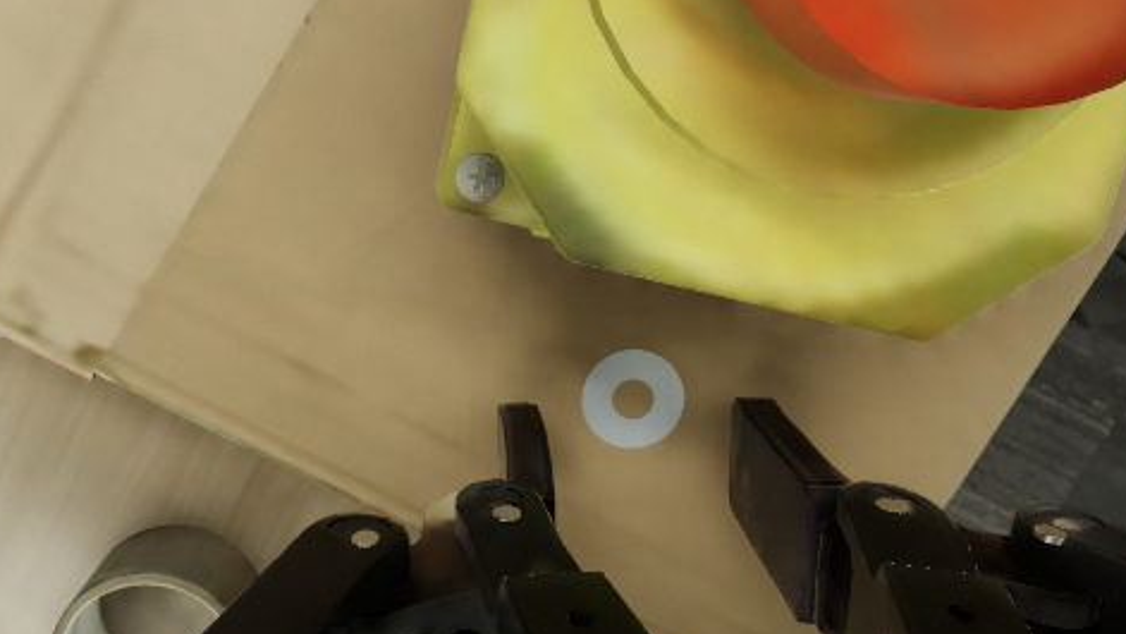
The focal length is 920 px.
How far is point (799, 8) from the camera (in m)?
0.070
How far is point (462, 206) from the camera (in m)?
0.116
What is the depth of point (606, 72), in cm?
9.4
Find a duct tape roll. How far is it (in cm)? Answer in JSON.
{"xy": [178, 551], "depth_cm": 42.8}
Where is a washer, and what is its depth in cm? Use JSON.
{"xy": [637, 367], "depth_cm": 17.0}
